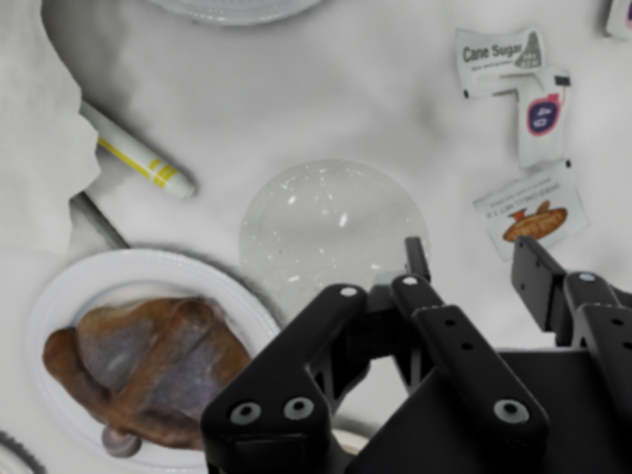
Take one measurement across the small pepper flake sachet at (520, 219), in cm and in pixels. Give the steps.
Physical size ≈ 6.1 cm
Edge pixels: (488, 234), (578, 193)
Apparent size = √((578 - 488)² + (234 - 193)²) = 99 px
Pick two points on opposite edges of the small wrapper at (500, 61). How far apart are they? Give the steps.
Physical size ≈ 5.0 cm
Edge pixels: (457, 64), (546, 58)
Apparent size = √((546 - 457)² + (64 - 58)²) = 89 px
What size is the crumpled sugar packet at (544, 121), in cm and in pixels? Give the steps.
Physical size ≈ 5.3 cm
Edge pixels: (541, 68), (547, 160)
Apparent size = √((547 - 541)² + (160 - 68)²) = 92 px
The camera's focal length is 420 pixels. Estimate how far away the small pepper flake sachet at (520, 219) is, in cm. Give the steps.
Distance from the camera = focal length × physical size / apparent size = 420 × 6.1 / 99 = 25.9 cm
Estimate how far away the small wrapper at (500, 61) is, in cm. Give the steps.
Distance from the camera = focal length × physical size / apparent size = 420 × 5.0 / 89 = 23.6 cm
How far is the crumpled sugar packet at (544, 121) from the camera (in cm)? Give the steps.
Distance from the camera = focal length × physical size / apparent size = 420 × 5.3 / 92 = 24.2 cm
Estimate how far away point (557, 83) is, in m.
0.235
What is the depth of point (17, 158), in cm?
23.9
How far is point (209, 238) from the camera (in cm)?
27.5
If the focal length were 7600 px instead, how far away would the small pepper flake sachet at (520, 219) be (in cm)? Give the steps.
Distance from the camera = focal length × physical size / apparent size = 7600 × 6.1 / 99 = 468.3 cm
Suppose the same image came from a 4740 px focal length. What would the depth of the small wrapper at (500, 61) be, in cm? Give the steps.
Distance from the camera = focal length × physical size / apparent size = 4740 × 5.0 / 89 = 266.3 cm
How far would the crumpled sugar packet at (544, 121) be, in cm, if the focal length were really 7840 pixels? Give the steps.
Distance from the camera = focal length × physical size / apparent size = 7840 × 5.3 / 92 = 451.7 cm
